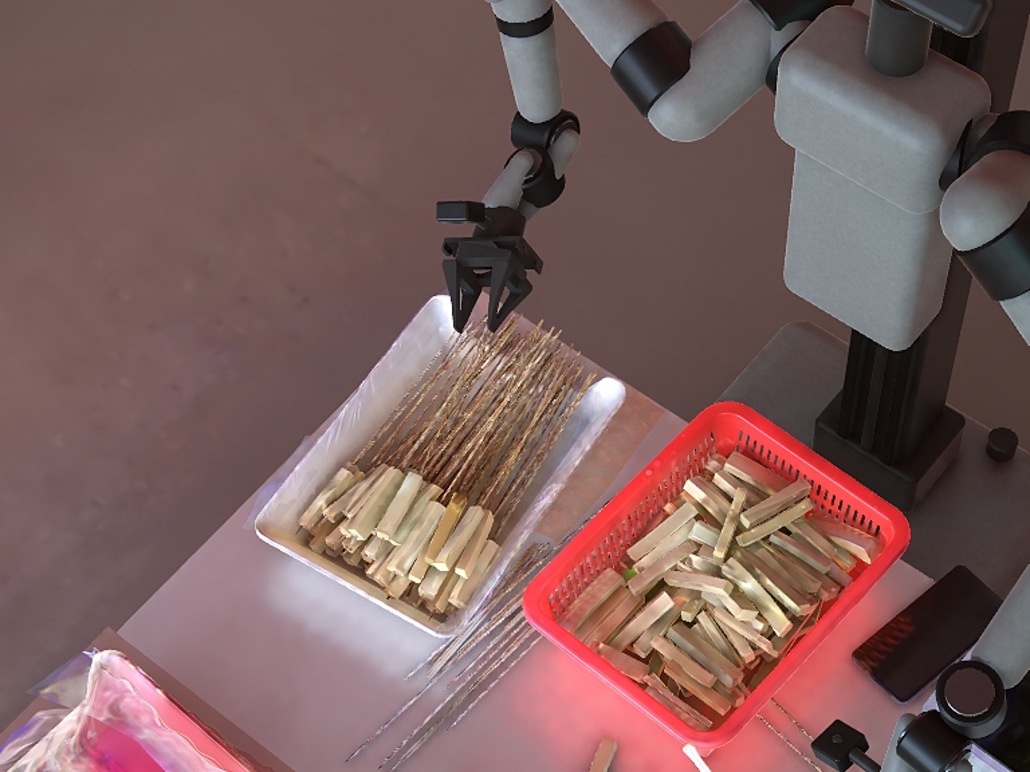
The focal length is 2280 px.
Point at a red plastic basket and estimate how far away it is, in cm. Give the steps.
Position in the image: (534, 598)
Edges: (626, 486), (810, 655)
Size in the image = √((810 - 626)² + (655 - 486)²) = 250 px
Real size ≈ 27.7 cm
Distance = focal length × real size / size in the image = 2280 × 27.7 / 250 = 252.6 cm
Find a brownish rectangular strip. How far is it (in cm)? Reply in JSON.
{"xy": [828, 586], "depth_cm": 242.8}
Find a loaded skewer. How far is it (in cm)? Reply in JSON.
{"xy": [440, 562], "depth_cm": 246.3}
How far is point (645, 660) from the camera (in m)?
2.478
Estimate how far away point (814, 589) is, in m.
2.422
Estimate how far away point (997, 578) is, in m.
2.941
